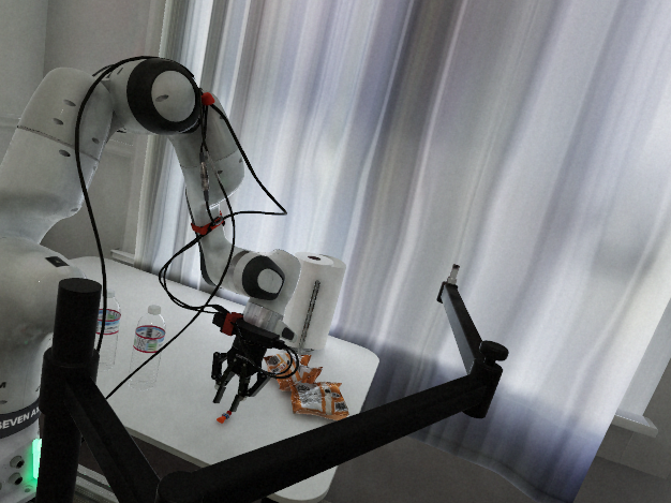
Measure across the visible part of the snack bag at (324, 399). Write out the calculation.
Physical span ≈ 13.3 cm
Endpoints: (290, 398), (345, 401)
Apparent span = sqrt((345 - 290)^2 + (401 - 398)^2) = 55 px
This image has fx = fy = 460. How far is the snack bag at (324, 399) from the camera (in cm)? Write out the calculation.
Distance = focal length * physical span / apparent span = 460 * 13.3 / 55 = 111.2 cm
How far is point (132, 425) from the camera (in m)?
0.921
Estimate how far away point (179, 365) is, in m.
1.183
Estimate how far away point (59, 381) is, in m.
0.369
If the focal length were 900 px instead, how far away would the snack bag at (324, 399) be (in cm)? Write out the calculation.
Distance = focal length * physical span / apparent span = 900 * 13.3 / 55 = 217.6 cm
